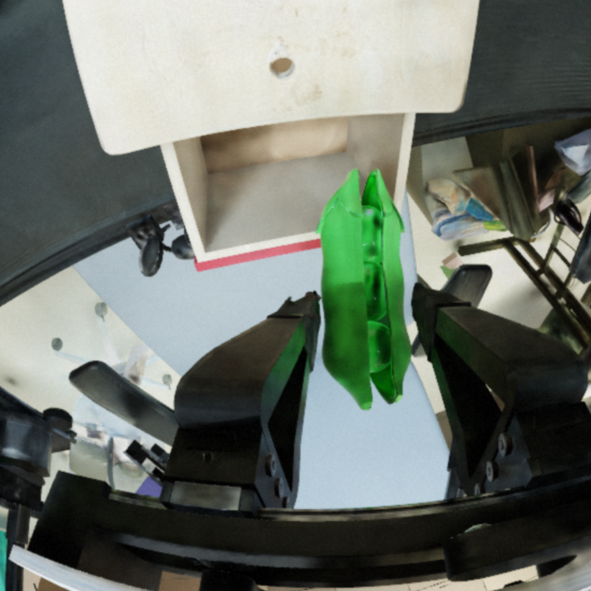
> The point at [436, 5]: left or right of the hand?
right
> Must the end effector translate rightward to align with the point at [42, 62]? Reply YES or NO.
NO
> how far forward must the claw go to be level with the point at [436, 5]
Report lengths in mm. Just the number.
30
